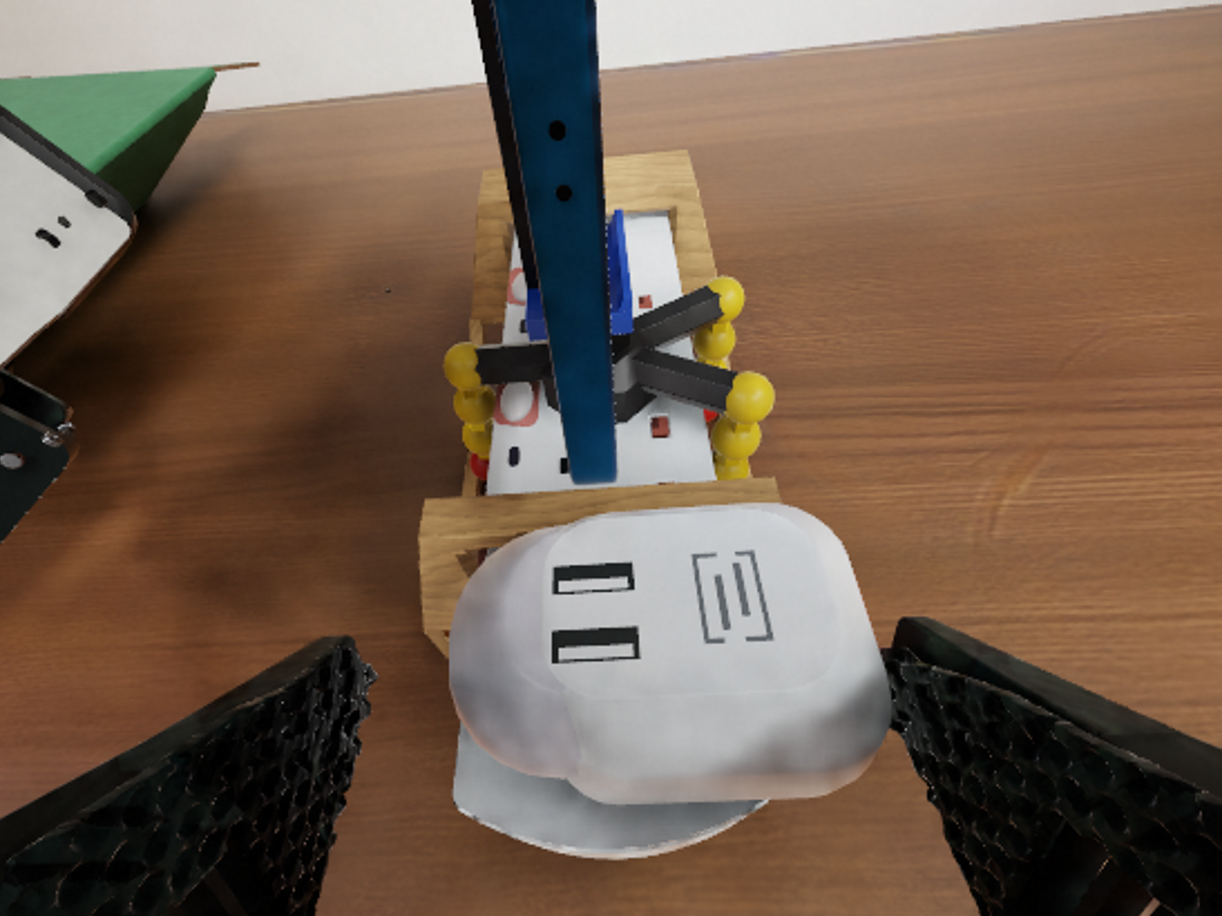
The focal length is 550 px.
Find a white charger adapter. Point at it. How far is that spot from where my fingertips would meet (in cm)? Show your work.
Where the fingertips would meet: pixel (621, 670), depth ≈ 9.5 cm
White charger adapter: pixel (673, 675), depth ≈ 7.9 cm
Ahead = object depth - fingertip depth = 7.9 - 9.5 = -1.6 cm
Right of the fingertips ≈ 0.6 cm
Down from the fingertips ≈ -0.4 cm
Total distance = √(ahead² + right² + down²) = √((-1.6)² + 0.6² + (-0.4)²) = 1.8 cm
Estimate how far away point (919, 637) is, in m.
0.088
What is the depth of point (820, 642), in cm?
8.0
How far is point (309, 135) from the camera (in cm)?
43.0
